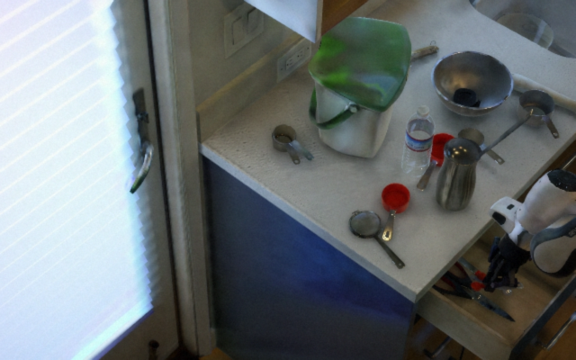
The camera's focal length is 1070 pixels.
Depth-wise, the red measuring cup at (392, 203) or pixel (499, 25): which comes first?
In this photo, of the red measuring cup at (392, 203) and pixel (499, 25), the one closer to the camera is the red measuring cup at (392, 203).
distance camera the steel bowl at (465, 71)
The z-distance from the camera to the steel bowl at (465, 71) is 2.63 meters.
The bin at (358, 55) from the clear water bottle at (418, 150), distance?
The estimated distance from the clear water bottle at (418, 150) to the bin at (358, 55) is 0.25 meters.
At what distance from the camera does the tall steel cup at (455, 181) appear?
The camera's distance to the tall steel cup at (455, 181) comes out to 2.30 meters.
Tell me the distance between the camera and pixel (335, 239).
From the look of it, pixel (335, 239) is 2.33 meters from the camera.
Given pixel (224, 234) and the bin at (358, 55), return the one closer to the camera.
Of pixel (224, 234) and the bin at (358, 55), the shallower in depth is the bin at (358, 55).
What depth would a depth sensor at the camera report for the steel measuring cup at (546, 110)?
The steel measuring cup at (546, 110) sits 2.58 meters from the camera.
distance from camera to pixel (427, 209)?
Pixel (427, 209) is at a depth of 2.38 meters.
